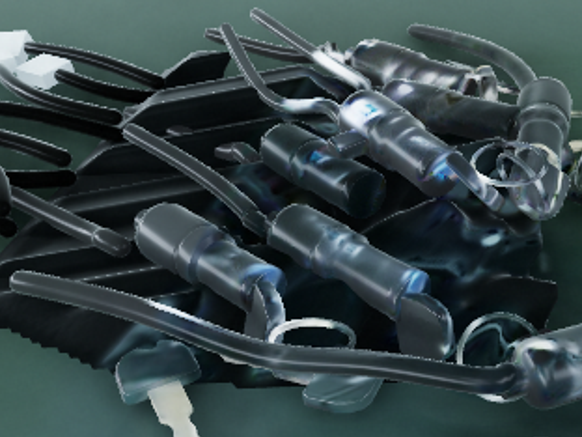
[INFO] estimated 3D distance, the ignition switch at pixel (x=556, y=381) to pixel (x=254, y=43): 27.3 centimeters.
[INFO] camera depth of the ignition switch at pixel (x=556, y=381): 21.7 centimeters.
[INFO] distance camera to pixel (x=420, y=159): 27.9 centimeters.
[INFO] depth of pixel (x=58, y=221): 33.0 centimeters.
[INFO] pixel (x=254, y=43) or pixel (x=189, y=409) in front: Pixel (x=189, y=409).
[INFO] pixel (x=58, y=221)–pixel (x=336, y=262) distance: 12.0 centimeters.
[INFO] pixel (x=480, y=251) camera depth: 26.8 centimeters.
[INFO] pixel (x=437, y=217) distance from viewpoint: 27.3 centimeters.
